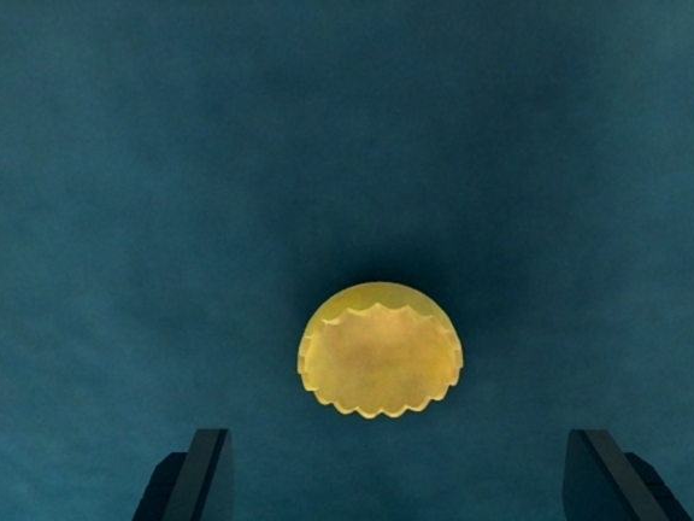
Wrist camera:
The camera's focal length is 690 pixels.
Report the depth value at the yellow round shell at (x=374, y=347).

The yellow round shell at (x=374, y=347) is at a depth of 21.8 centimetres.

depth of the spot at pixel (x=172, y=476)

The spot at pixel (x=172, y=476) is at a depth of 13.7 centimetres.

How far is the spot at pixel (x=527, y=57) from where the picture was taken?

The distance from the camera to the spot at pixel (x=527, y=57) comes out to 15.8 centimetres.

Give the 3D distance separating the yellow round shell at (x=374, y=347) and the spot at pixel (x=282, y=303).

Measured in 3D, the distance from the yellow round shell at (x=374, y=347) to the spot at pixel (x=282, y=303) is 3.3 centimetres.

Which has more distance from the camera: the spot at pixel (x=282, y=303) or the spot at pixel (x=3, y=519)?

Comparing how far the spot at pixel (x=3, y=519) and the spot at pixel (x=282, y=303) are from the camera, the farther is the spot at pixel (x=3, y=519).

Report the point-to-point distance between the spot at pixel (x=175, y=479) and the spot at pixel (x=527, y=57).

As the crow flies, the spot at pixel (x=175, y=479) to the spot at pixel (x=527, y=57) is 11.8 centimetres.

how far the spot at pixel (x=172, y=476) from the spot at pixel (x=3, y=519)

Going straight from the spot at pixel (x=172, y=476) to the spot at pixel (x=3, y=519) covers 19.9 centimetres.

